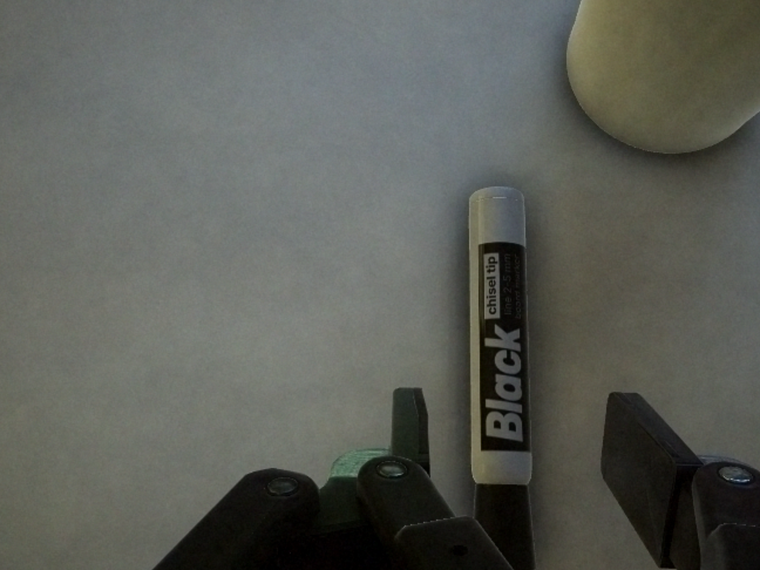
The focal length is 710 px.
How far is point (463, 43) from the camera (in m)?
0.255
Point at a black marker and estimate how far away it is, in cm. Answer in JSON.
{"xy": [501, 323], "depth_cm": 21.3}
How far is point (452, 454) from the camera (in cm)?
22.3
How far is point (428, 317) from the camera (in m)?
0.233
